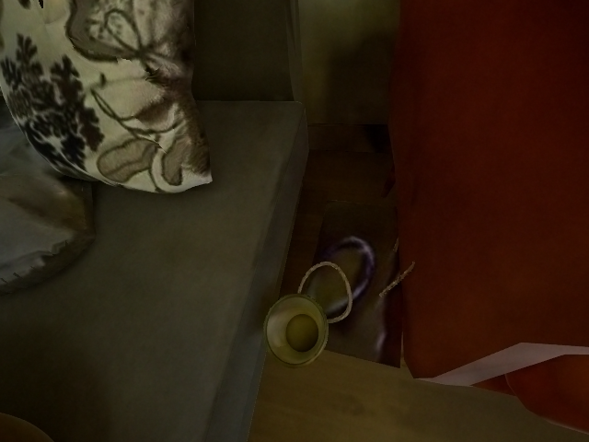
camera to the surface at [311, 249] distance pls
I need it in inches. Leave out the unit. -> 29.5
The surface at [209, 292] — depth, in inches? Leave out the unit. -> 11.0
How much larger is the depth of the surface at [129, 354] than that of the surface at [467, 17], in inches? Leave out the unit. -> 1.5
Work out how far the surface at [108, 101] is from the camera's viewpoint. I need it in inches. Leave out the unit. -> 10.3
